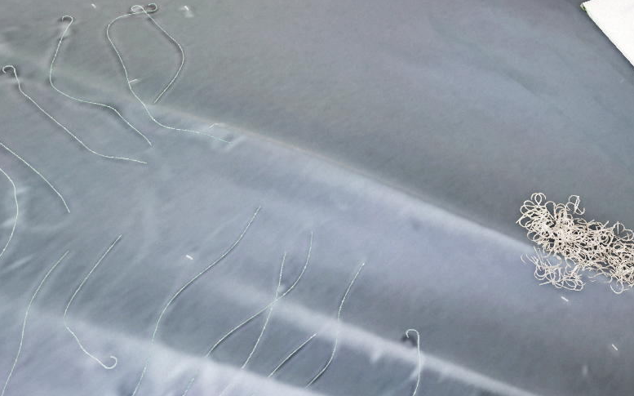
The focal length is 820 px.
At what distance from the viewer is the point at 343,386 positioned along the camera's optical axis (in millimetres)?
462

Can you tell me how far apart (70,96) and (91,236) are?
10.8cm

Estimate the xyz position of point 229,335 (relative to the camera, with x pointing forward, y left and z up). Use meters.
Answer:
(0.469, 0.050, -0.079)

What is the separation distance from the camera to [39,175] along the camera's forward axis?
50.7 cm

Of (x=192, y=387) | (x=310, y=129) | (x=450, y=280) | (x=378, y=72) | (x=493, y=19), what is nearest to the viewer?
(x=192, y=387)

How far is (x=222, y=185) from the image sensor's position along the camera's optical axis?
52.2 cm

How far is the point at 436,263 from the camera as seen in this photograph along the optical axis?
1.688 ft

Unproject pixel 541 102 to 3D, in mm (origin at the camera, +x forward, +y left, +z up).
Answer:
(601, -165, 70)

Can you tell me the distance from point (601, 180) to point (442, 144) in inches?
4.48

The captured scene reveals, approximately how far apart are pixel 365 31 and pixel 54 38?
0.22m

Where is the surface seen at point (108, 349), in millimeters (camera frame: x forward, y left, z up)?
(453, 116, -84)

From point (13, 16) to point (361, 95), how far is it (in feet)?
0.82

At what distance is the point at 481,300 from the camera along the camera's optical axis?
0.51m

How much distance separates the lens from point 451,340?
488mm

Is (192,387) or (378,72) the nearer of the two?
(192,387)

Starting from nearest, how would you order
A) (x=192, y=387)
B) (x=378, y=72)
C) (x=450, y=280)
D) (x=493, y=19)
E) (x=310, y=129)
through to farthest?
(x=192, y=387)
(x=450, y=280)
(x=310, y=129)
(x=378, y=72)
(x=493, y=19)

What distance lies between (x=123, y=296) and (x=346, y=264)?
0.443 feet

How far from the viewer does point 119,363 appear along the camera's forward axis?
450 mm

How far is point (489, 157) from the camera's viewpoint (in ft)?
1.86

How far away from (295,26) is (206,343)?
258mm

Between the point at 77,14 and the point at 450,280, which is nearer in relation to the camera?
the point at 450,280

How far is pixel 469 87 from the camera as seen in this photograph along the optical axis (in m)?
0.60

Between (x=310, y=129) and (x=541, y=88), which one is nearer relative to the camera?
(x=310, y=129)
